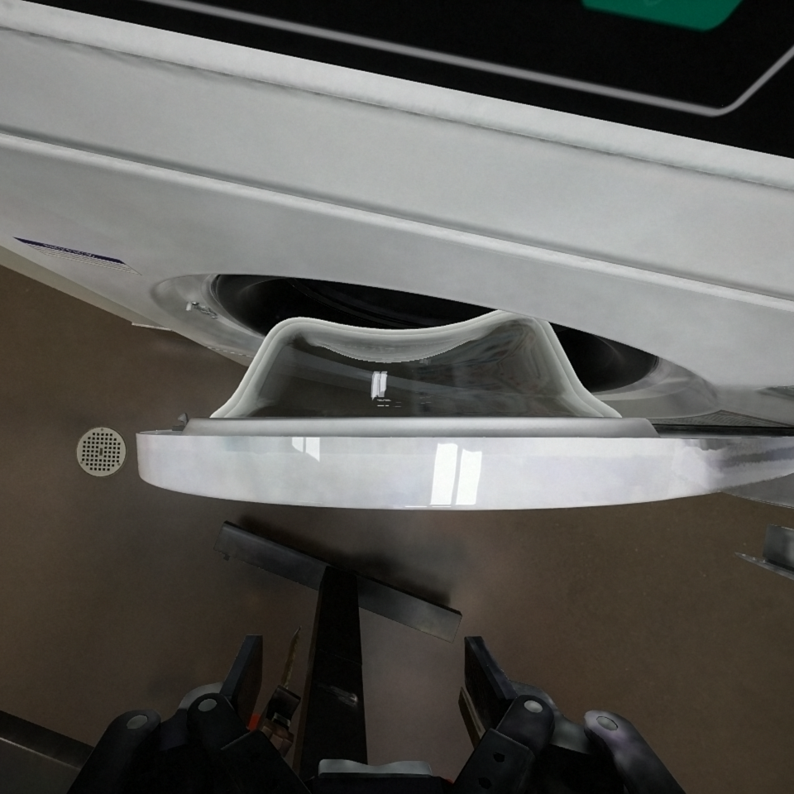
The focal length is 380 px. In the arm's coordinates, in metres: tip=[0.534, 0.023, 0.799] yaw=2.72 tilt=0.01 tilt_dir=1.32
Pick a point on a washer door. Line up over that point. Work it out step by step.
Washer door: pixel (490, 372)
Where the gripper would land: (349, 454)
Offset right in the image ≈ 0.093 m
Offset up in the image ≈ 0.133 m
Image right, in the arm's axes = (cos(yaw), sin(yaw)) = (cos(2.72), sin(2.72)) = (-0.912, 0.409)
Image up, in the arm's axes = (-sin(yaw), cos(yaw)) = (-0.409, -0.912)
Move = offset right * image right + offset up * image up = 0.093 * (-0.912, 0.409) + 0.133 * (-0.409, -0.912) = (-0.139, -0.083) m
Goal = tip + move = (0.534, 0.023) + (-0.139, -0.083) = (0.395, -0.060) m
Distance to move = sqrt((-0.139)^2 + (-0.083)^2) = 0.162 m
Lined up before the move (within 0.02 m)? 0.162 >= 0.02, so no
